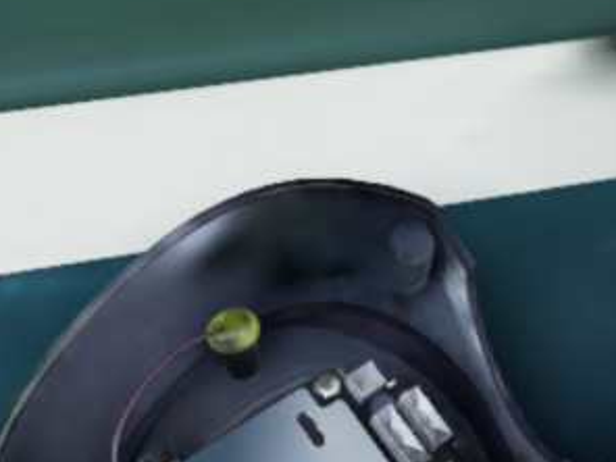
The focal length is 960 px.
[request] The surface at (558, 271) — depth, in inches?
[reply] Looks like 8.1 inches.
[request] Work out how far the surface at (261, 171) is from the camera's viewpoint. (in inches)
[reply] Somewhere near 8.5 inches.
[request] Along the viewing direction, how far away is the surface at (504, 411), in inches?
[reply] 6.5 inches, roughly.
